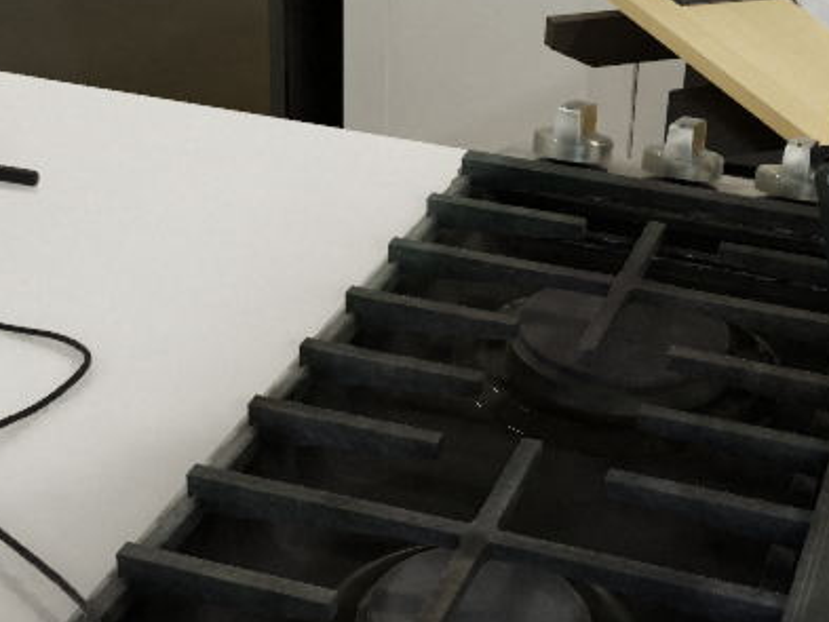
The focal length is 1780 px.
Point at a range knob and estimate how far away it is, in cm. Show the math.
Pixel: (583, 135)
Edge pixels: (572, 101), (572, 162)
Size in the image = 162 - 101 = 61 px
True size: about 3.9 cm
Depth = focal length * true size / size in the image = 1780 * 3.9 / 61 = 113.8 cm
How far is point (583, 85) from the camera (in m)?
2.603
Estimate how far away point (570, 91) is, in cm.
261.4
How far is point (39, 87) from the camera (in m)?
1.186
